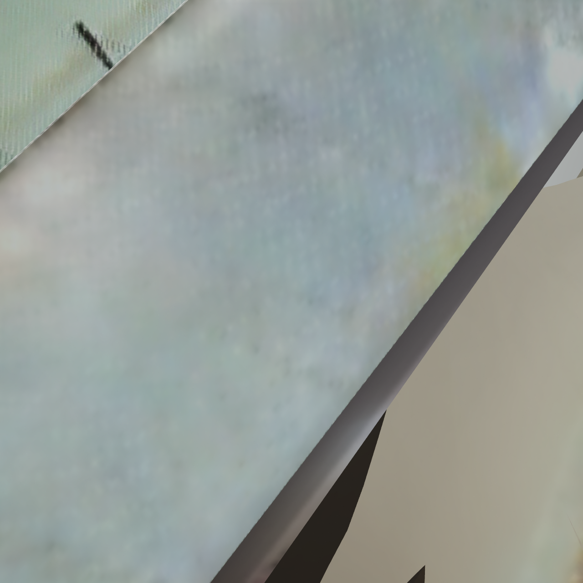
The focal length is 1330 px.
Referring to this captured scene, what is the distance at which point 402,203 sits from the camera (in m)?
0.290

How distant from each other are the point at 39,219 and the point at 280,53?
63mm

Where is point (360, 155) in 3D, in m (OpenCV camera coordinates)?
(0.015, -0.029, 0.279)

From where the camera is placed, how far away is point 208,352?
25.8 cm

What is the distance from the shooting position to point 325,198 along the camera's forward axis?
274 mm

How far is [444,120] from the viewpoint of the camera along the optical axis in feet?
0.972

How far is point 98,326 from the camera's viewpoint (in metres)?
0.239

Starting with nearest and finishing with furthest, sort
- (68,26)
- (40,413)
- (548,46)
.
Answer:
1. (40,413)
2. (548,46)
3. (68,26)

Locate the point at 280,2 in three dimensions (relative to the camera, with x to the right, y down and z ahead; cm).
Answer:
(-0.2, -5.6, 25.9)

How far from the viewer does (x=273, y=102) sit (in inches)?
10.28

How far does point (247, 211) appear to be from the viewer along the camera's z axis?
0.260 m

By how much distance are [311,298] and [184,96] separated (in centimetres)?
5.3

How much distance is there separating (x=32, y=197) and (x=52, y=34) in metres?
0.176

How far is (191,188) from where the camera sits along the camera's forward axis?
9.84 inches

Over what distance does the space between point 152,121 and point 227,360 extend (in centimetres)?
5.0

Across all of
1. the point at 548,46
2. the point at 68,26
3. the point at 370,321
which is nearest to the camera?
the point at 370,321

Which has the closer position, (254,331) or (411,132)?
(254,331)

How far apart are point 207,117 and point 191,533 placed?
0.266 feet

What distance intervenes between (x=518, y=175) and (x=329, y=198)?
63 mm

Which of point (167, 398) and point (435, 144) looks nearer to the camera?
point (167, 398)

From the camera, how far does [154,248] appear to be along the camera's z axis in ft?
0.806

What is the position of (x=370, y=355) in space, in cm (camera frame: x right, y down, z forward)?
(1.7, 1.4, 28.9)

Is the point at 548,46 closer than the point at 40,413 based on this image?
No
